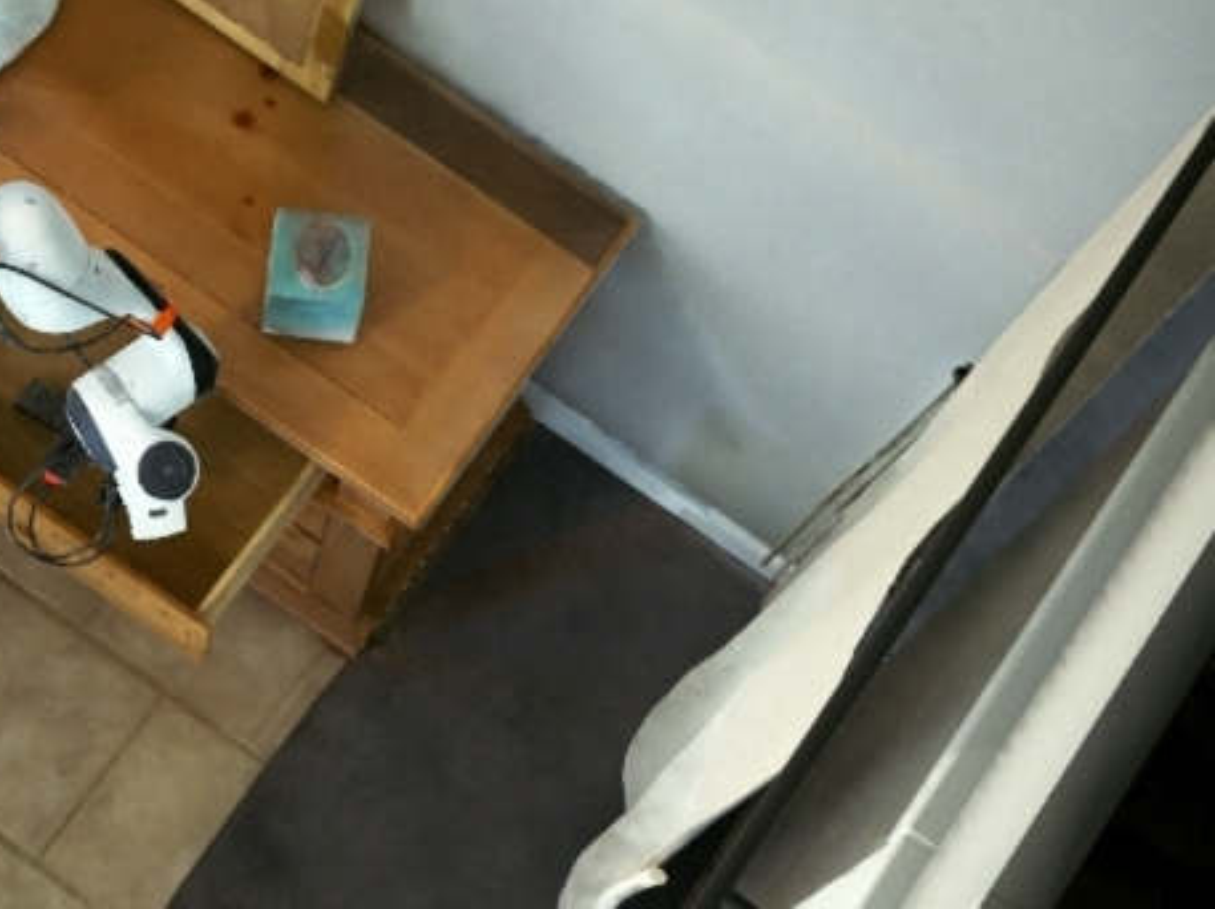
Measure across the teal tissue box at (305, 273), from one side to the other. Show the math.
Actual span ≈ 11.6 cm
Edge pixels: (269, 269), (366, 280)
Span in the image = √((366 - 269)² + (280 - 269)²) = 98 px
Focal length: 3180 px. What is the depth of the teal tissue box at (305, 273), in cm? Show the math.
Depth = focal length · actual span / span in the image = 3180 · 11.6 / 98 = 376.4 cm
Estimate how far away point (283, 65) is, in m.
3.950
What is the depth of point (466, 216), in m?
3.948
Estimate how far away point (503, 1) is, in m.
3.748
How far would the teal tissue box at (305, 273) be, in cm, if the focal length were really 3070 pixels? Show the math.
Depth = focal length · actual span / span in the image = 3070 · 11.6 / 98 = 363.4 cm
